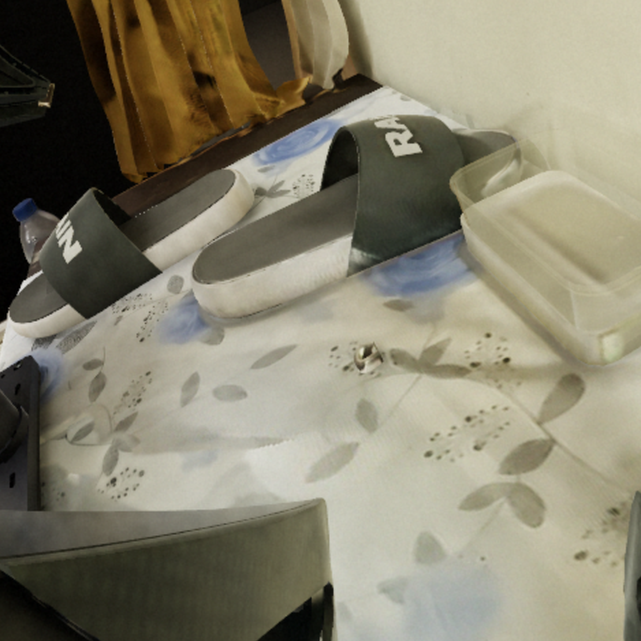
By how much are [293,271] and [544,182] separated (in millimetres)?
191

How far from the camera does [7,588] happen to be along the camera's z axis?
0.019 m

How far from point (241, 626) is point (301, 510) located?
19 millimetres

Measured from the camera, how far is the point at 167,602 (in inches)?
1.12

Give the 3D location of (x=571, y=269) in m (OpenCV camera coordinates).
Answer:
(0.143, -0.028, 0.340)

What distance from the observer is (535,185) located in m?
0.418

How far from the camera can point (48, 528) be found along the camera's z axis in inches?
1.15

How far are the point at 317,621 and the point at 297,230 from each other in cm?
43.6

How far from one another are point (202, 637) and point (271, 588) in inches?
0.53

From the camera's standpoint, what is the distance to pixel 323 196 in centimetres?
52.1

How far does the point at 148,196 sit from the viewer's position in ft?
2.543

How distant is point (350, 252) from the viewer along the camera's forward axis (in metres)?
0.453

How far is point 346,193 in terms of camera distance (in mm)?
513

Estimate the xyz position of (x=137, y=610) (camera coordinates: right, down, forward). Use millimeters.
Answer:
(-8, 13, 25)

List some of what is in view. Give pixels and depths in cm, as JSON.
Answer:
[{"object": "clear plastic container", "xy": [603, 222], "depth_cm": 36.0}, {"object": "slide sandal", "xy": [100, 238], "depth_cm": 55.6}]
